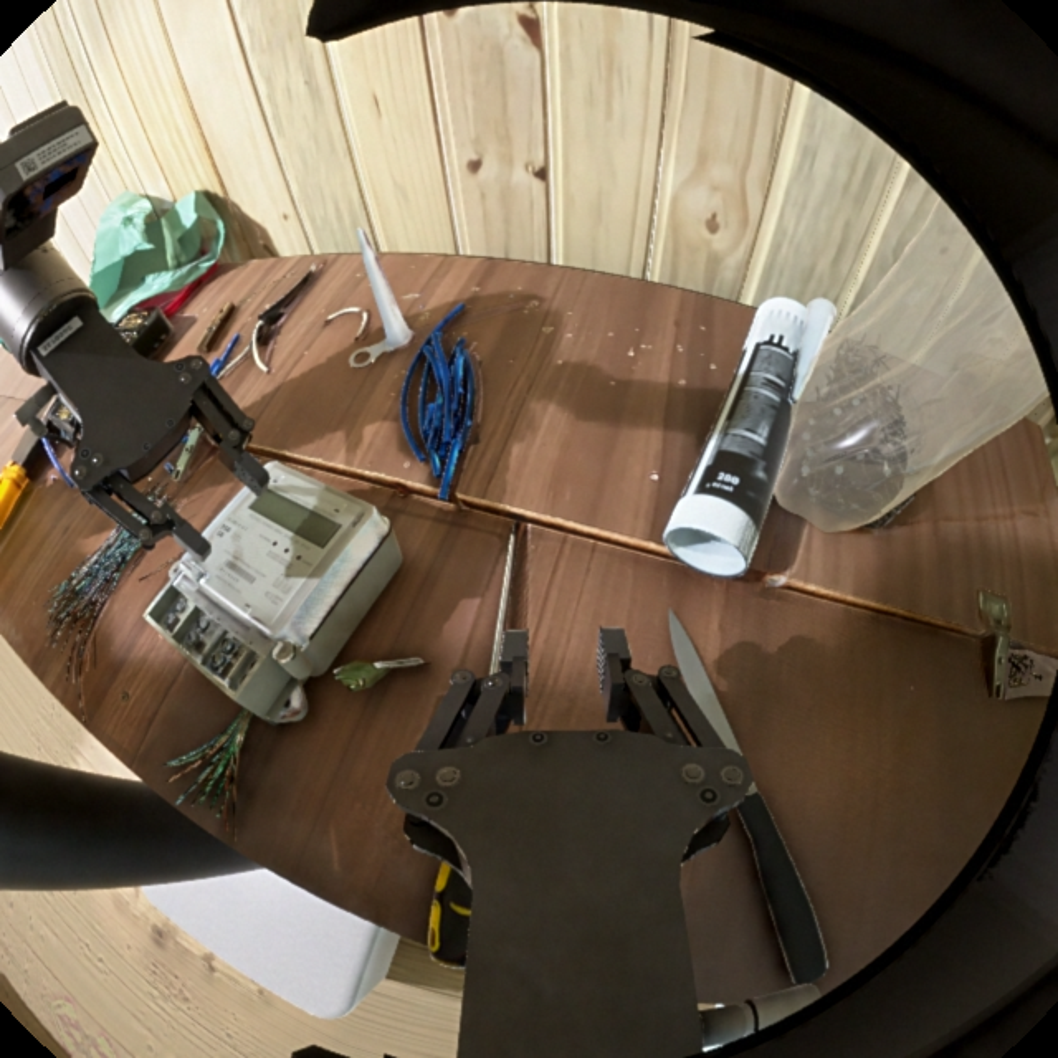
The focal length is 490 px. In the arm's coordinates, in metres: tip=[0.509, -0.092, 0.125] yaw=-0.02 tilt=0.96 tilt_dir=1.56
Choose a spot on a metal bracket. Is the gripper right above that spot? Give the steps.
Metal bracket: pixel (997, 619)
Where the gripper would land: (561, 686)
Gap right in the image ≈ 0.339 m
Gap up in the image ≈ 0.010 m
Image right, in the arm's axes = (cos(yaw), sin(yaw)) = (cos(-0.02), sin(-0.02)) = (1.000, -0.020)
Image up, in the arm's axes = (-sin(yaw), cos(yaw)) = (0.020, 1.000)
Move = gap right × image right + gap up × image up = 0.339 × (1.000, -0.020) + 0.010 × (0.020, 1.000) = (0.339, 0.003) m
Goal = tip + move = (0.509, -0.092) + (0.339, 0.003) = (0.848, -0.089) m
Distance to move = √(0.339² + 0.003²) = 0.339 m
Lined up (within 0.02 m)? 0.339 ≥ 0.02, so no
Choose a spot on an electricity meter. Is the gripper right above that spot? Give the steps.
Electricity meter: pixel (291, 541)
Where the gripper would land: (561, 686)
Gap right in the image ≈ -0.141 m
Gap up in the image ≈ 0.062 m
Image right, in the arm's axes = (cos(yaw), sin(yaw)) = (cos(-0.02), sin(-0.02)) = (1.000, -0.020)
Image up, in the arm's axes = (-sin(yaw), cos(yaw)) = (0.020, 1.000)
Move = gap right × image right + gap up × image up = -0.141 × (1.000, -0.020) + 0.062 × (0.020, 1.000) = (-0.140, 0.065) m
Goal = tip + move = (0.509, -0.092) + (-0.140, 0.065) = (0.369, -0.027) m
Distance to move = √((-0.140)² + 0.065²) = 0.154 m
Lined up (within 0.02 m)? 0.154 ≥ 0.02, so no
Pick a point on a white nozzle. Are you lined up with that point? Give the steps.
White nozzle: pixel (397, 341)
Where the gripper would land: (561, 686)
Gap right in the image ≈ -0.121 m
Gap up in the image ≈ 0.260 m
Image right, in the arm's axes = (cos(yaw), sin(yaw)) = (cos(-0.02), sin(-0.02)) = (1.000, -0.020)
Image up, in the arm's axes = (-sin(yaw), cos(yaw)) = (0.020, 1.000)
Move = gap right × image right + gap up × image up = -0.121 × (1.000, -0.020) + 0.260 × (0.020, 1.000) = (-0.116, 0.262) m
Goal = tip + move = (0.509, -0.092) + (-0.116, 0.262) = (0.393, 0.170) m
Distance to move = √((-0.116)² + 0.262²) = 0.287 m
Lined up (within 0.02 m)? 0.287 ≥ 0.02, so no
